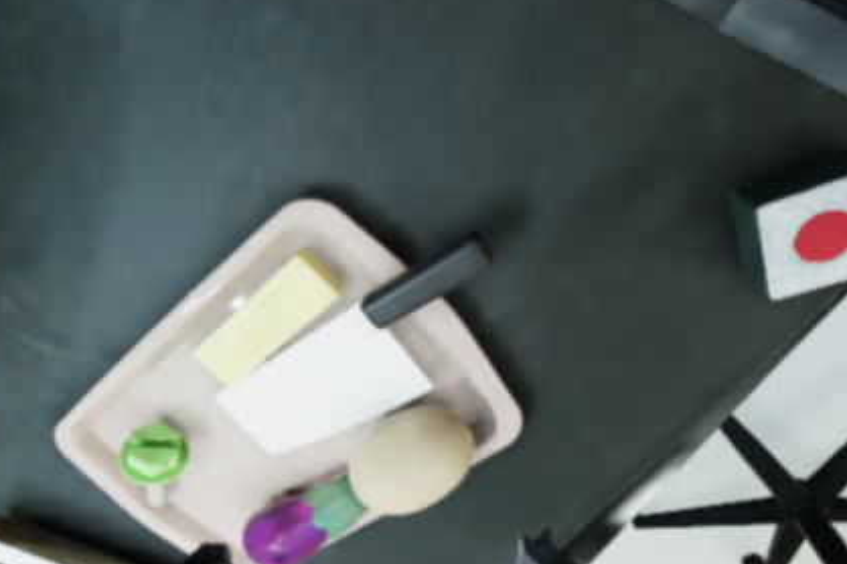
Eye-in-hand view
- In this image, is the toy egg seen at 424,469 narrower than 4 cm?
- No
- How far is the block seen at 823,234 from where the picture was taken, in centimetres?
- Maybe 18.8 cm.
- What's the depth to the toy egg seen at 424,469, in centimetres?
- Around 23.8 cm.
